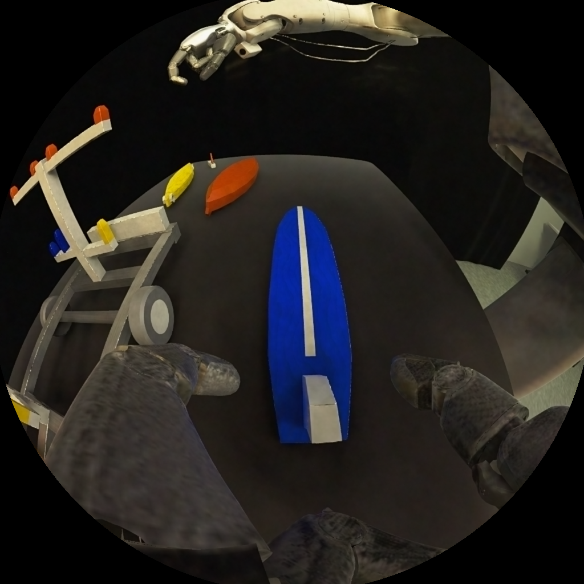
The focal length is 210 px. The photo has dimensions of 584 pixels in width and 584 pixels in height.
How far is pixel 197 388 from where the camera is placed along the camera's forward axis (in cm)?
6.0

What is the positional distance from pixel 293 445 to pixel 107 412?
0.11 metres

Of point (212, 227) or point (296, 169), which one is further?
point (296, 169)

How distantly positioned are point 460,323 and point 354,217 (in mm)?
184

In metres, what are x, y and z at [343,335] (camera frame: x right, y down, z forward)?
(0.032, 0.027, 0.126)

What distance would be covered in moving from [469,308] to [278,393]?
19.8 cm

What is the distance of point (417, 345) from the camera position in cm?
13.4

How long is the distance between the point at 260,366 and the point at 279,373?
2.2 cm

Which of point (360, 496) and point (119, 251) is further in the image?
point (119, 251)

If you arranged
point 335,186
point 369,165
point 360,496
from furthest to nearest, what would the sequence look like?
1. point 369,165
2. point 335,186
3. point 360,496

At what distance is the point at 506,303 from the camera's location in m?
0.18

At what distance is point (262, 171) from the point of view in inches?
15.74

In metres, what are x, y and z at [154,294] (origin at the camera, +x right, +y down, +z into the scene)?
(-0.093, 0.002, 0.118)

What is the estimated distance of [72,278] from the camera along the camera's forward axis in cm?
13.4

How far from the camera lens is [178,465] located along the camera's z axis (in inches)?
0.52

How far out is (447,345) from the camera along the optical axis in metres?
0.13

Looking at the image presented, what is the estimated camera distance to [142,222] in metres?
0.16
